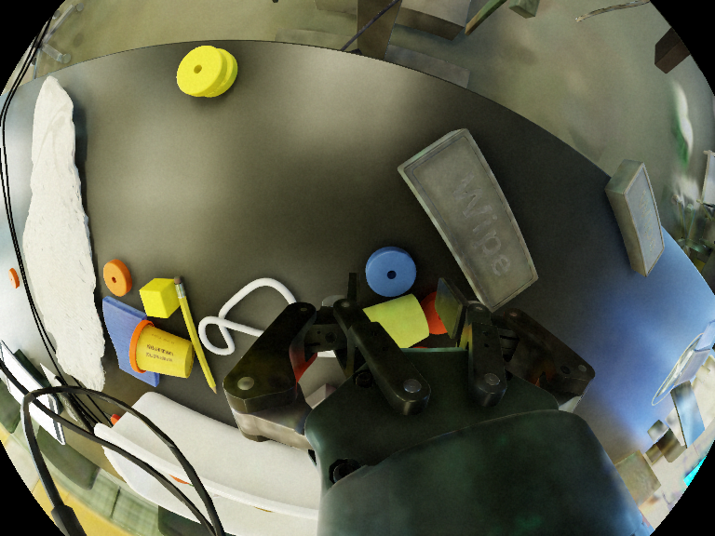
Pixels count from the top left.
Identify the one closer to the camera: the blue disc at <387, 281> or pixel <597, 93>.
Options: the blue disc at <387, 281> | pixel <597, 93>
the blue disc at <387, 281>
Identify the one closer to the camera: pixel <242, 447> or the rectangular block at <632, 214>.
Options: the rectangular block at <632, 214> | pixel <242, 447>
the rectangular block at <632, 214>
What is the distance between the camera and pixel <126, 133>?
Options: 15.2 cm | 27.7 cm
15.2 cm
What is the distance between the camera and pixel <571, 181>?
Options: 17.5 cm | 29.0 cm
17.5 cm
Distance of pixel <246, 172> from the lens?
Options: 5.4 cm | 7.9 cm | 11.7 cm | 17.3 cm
17.3 cm
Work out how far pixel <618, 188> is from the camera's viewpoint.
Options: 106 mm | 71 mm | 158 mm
158 mm
